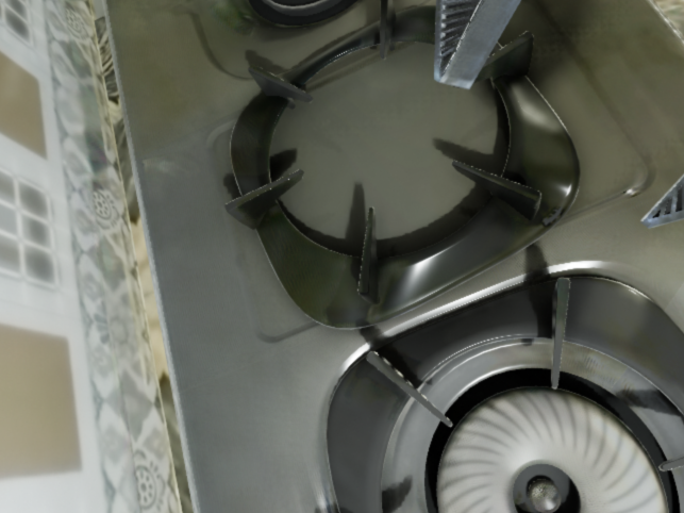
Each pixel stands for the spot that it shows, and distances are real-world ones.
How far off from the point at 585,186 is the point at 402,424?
0.606 feet

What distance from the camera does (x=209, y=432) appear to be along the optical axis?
33.1 centimetres

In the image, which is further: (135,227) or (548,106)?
(135,227)

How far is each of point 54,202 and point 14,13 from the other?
9.46 inches

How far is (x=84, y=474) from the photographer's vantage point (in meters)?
0.401

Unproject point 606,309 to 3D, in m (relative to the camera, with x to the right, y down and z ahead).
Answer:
(0.146, 0.029, 0.277)

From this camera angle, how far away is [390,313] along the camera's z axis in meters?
0.315

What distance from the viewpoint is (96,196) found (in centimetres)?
57.0

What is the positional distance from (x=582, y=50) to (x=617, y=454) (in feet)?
0.843

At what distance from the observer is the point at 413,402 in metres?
0.304

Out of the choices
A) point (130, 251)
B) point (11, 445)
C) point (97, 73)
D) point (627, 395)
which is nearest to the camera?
point (627, 395)

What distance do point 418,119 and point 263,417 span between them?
0.750 ft

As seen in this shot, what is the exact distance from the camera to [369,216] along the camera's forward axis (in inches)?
12.08

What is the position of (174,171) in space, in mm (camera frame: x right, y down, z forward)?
(-132, -67, 407)

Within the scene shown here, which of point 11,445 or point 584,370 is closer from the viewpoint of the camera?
point 584,370

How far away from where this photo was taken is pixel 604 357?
282 millimetres

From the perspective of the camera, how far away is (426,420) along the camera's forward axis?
0.304 metres
